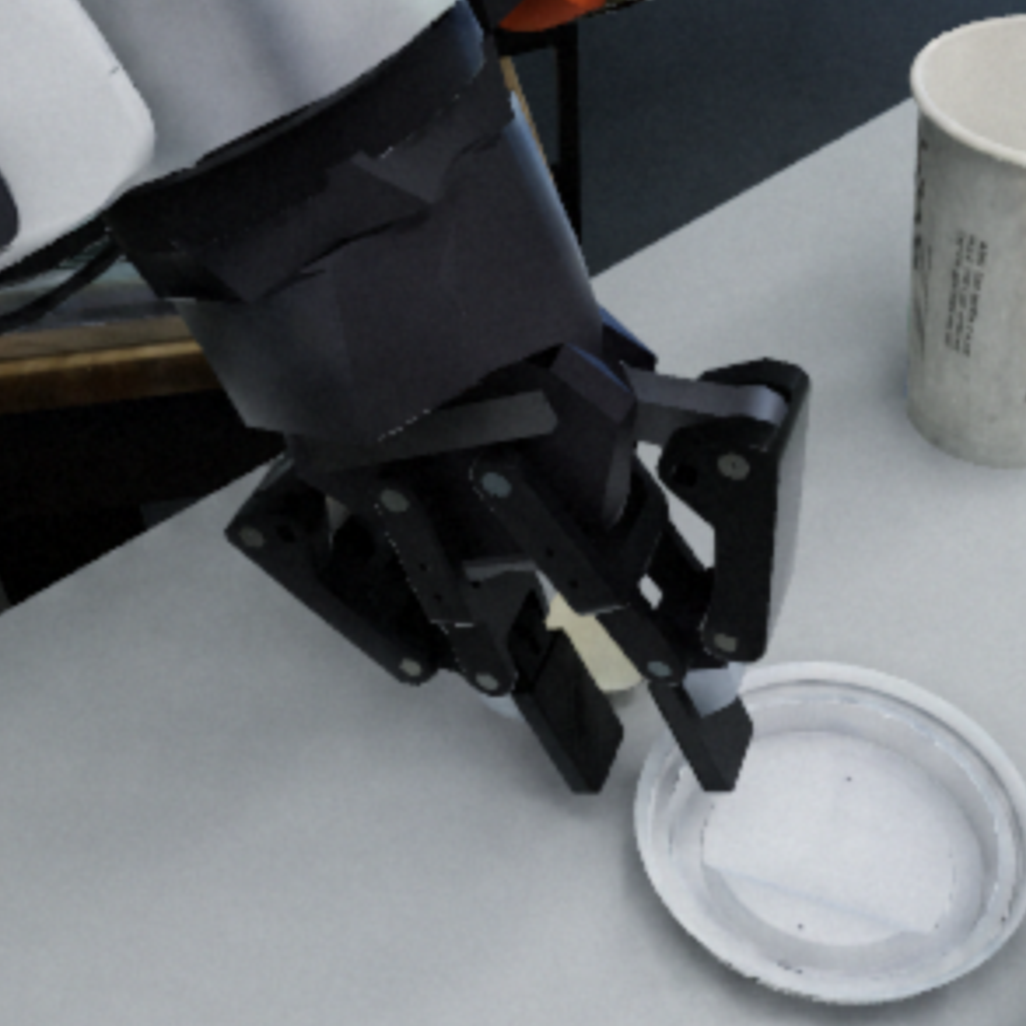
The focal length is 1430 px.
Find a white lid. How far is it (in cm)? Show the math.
Pixel: (842, 782)
Edge pixels: (655, 742), (1018, 924)
Size in pixels = sqrt((1018 - 655)^2 + (924 - 742)^2) = 406 px
Physical size: about 9.3 cm
Distance = focal length * physical size / size in pixels = 1430 * 9.3 / 406 = 32.8 cm
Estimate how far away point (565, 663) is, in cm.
34.1
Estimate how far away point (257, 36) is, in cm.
20.7
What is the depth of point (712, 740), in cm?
32.3
